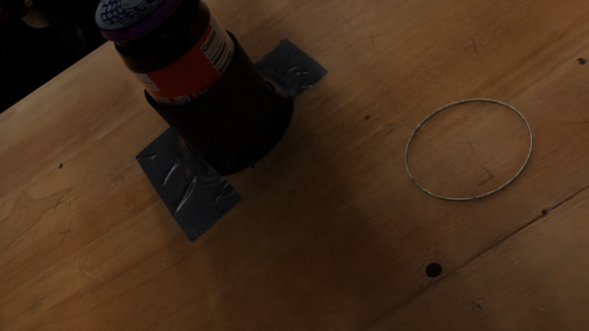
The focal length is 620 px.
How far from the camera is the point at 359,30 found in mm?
507

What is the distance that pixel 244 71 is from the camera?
449 millimetres

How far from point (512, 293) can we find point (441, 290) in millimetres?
38

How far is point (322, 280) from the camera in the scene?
1.258ft

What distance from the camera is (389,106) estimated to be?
0.444 metres

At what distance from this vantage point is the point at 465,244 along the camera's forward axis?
357mm

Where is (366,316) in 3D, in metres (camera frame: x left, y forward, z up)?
(-0.041, 0.357, -0.087)

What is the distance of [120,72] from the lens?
2.050ft

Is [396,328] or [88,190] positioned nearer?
[396,328]

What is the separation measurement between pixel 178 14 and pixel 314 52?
14.6 centimetres

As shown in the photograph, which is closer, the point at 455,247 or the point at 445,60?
the point at 455,247

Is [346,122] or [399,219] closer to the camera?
[399,219]

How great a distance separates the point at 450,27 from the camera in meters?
0.465

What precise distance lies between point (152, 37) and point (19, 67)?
24.61 inches

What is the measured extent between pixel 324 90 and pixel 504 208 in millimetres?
178

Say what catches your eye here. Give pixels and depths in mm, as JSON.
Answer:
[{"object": "dark taped holder", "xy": [175, 163], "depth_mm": 505}, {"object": "rubber band", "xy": [498, 102], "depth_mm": 402}, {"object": "jelly jar", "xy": [156, 60], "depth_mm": 407}]

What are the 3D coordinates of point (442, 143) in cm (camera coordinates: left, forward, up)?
(-9.6, 40.5, 1.4)

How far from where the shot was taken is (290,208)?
428 mm
